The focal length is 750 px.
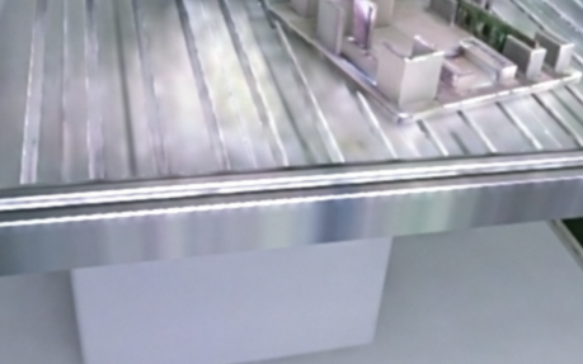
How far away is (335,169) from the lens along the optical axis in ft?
1.700

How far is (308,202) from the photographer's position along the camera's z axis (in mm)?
490

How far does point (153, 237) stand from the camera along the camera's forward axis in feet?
1.574

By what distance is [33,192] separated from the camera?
0.476m

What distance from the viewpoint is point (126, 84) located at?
0.592 m

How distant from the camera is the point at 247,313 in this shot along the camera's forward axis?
1.168 m

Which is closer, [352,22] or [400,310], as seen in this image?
[352,22]

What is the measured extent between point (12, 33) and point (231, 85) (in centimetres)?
19.1

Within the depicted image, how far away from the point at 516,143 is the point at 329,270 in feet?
2.046

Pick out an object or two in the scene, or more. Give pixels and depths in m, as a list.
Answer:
- grey parts holder (405, 38): 0.685 m
- green ram stick (494, 39): 0.674 m

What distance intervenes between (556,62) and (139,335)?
2.480ft

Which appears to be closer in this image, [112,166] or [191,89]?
[112,166]

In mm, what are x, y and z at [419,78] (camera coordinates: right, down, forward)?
(100, -81, 575)

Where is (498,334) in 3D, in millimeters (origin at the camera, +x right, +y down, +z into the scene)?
(379, 279, 1326)

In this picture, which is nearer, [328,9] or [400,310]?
[328,9]

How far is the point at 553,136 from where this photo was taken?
57.7 cm

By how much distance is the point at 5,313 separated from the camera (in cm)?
130.9

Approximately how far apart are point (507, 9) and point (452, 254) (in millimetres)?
796
